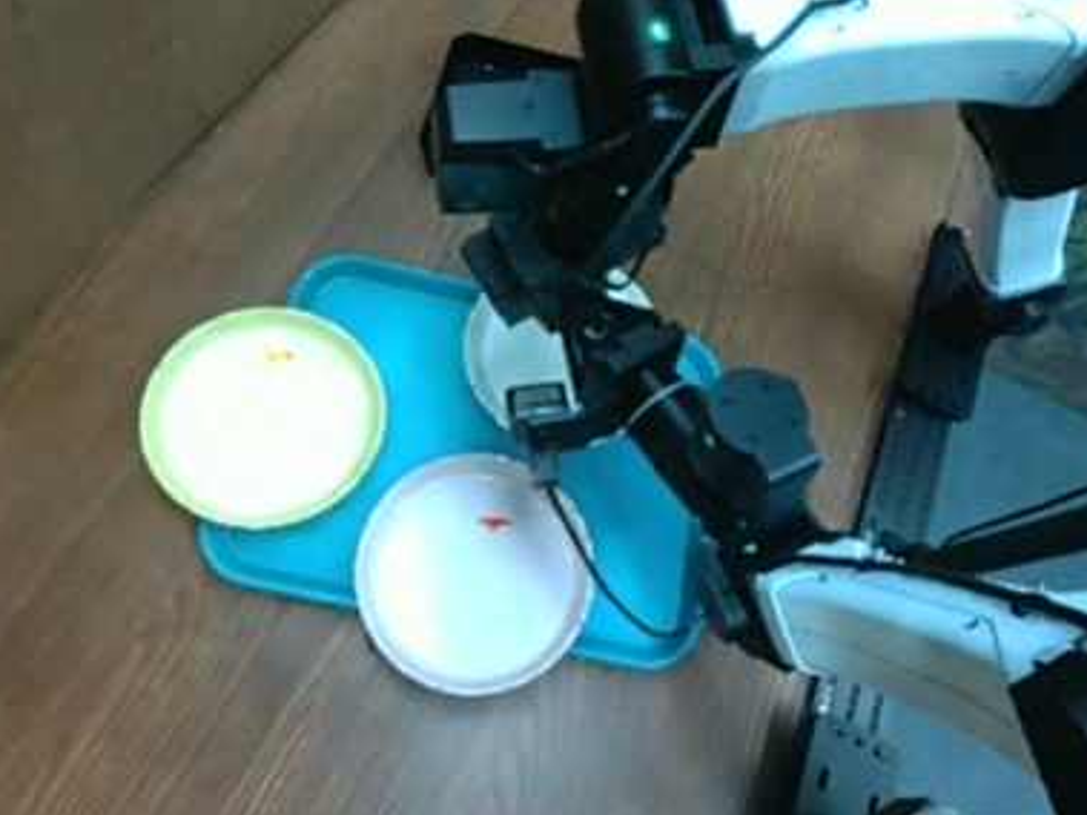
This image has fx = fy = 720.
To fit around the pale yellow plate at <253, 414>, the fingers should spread 7.3 inches.
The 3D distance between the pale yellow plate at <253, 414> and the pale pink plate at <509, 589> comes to 10.1 inches.
